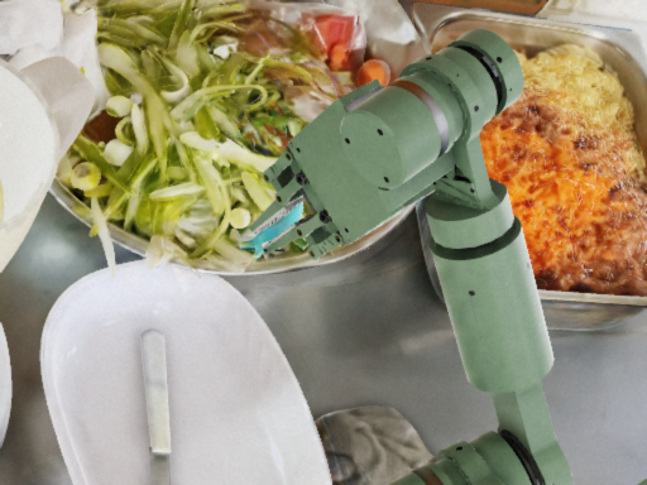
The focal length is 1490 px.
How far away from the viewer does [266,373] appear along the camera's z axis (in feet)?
4.42

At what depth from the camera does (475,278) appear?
0.97 m

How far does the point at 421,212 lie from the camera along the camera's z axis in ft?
4.95

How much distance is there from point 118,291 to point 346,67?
0.35 metres

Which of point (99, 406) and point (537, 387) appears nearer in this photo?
point (537, 387)

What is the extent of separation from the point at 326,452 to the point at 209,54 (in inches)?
14.96

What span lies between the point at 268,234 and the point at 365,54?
33.1cm

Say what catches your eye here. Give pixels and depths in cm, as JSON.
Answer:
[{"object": "white handled knife", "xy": [158, 435], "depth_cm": 130.1}]

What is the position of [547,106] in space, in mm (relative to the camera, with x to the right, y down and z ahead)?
(231, -140, 1534)

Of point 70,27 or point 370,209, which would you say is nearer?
point 370,209

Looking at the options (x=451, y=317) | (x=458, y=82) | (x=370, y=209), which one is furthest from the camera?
(x=370, y=209)

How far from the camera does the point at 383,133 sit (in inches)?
35.20

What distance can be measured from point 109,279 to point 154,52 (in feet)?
0.72

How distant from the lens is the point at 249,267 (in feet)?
4.31

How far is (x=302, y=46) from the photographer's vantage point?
1.48m

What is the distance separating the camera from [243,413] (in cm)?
135.4

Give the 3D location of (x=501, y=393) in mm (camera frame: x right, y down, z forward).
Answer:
(125, 107, 1051)

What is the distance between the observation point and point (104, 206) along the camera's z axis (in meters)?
1.31
